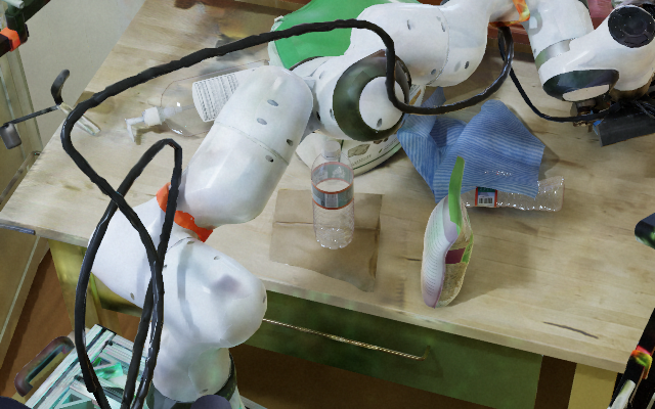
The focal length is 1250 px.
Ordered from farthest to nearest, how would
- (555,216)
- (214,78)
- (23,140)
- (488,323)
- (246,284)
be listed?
(23,140)
(214,78)
(555,216)
(488,323)
(246,284)

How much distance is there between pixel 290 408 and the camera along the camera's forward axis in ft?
8.246

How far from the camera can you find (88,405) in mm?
1889

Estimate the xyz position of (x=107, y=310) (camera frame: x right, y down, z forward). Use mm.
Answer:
(-393, 190, 2233)

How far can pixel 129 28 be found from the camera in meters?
2.363

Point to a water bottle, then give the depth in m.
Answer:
(336, 235), 1.931 m

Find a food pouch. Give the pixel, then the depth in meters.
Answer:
(438,286), 1.839 meters

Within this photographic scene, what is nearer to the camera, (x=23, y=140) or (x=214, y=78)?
(x=214, y=78)

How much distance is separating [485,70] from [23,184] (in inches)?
32.99

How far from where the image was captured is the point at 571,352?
181.7cm

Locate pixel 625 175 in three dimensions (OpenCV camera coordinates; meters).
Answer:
(0.492, -0.048, 2.059)

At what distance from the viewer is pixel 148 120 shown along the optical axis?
2.111 meters

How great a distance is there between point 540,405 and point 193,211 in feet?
3.877

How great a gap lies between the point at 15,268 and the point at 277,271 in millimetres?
1176

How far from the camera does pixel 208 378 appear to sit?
1.658m

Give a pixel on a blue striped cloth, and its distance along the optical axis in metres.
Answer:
(486, 130), 2.061 metres

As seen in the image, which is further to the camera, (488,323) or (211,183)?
(488,323)

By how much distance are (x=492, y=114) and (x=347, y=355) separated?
47.1 centimetres

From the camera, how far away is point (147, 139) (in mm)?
2148

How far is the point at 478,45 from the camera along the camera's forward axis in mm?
1704
